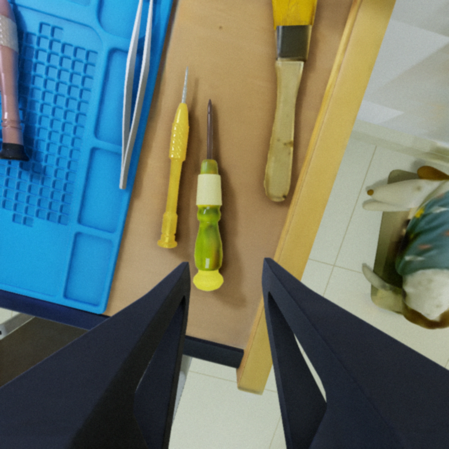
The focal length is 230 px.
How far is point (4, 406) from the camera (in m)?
0.034
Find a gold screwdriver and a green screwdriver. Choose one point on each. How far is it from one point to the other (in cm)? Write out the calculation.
Gold screwdriver: at (179, 151), depth: about 14.7 cm
Green screwdriver: at (207, 186), depth: about 14.6 cm
Difference in the image plane: about 2.8 cm
Depth difference = 14.7 - 14.6 = 0.1 cm
Total distance = sqrt(difference in the image plane^2 + depth difference^2) = sqrt(2.8^2 + 0.1^2) = 2.8 cm
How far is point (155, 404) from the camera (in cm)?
7.4
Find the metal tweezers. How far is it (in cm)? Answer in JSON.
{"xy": [129, 144], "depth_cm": 14.7}
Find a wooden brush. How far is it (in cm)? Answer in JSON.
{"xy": [298, 14], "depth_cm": 14.0}
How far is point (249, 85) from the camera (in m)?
0.151
